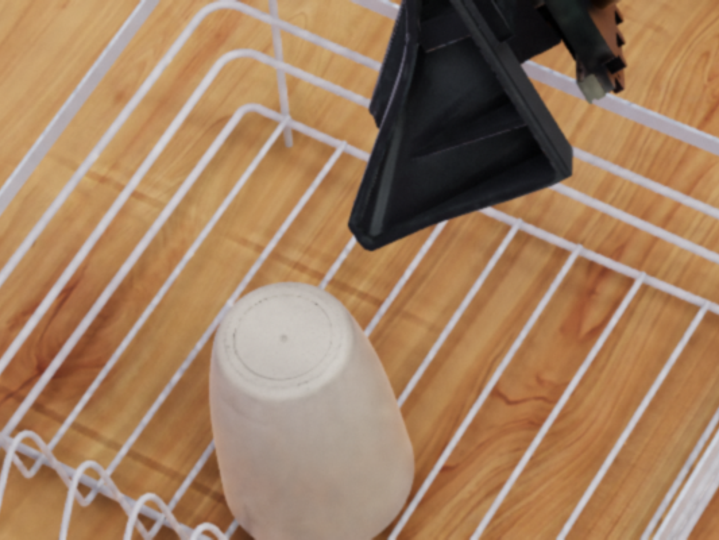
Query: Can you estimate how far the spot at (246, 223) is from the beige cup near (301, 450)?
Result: 20.4 centimeters
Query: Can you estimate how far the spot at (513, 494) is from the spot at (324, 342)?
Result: 14.7 centimeters
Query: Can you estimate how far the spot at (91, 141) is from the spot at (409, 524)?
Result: 24.7 centimeters
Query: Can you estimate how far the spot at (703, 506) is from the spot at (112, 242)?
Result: 29.8 centimeters
